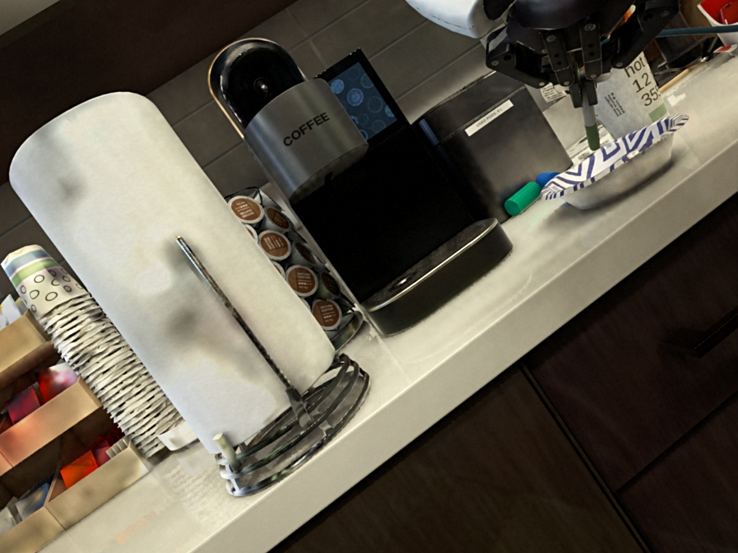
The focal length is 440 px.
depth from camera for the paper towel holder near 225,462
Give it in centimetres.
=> 37.5
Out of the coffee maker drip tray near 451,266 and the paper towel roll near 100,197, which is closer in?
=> paper towel roll
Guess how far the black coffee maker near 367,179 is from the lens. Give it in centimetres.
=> 60.9
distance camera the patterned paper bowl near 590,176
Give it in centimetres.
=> 54.9
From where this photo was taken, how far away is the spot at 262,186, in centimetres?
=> 93.1
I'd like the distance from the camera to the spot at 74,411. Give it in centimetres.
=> 69.4
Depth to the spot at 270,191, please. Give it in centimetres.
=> 93.2
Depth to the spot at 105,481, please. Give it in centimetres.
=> 70.4
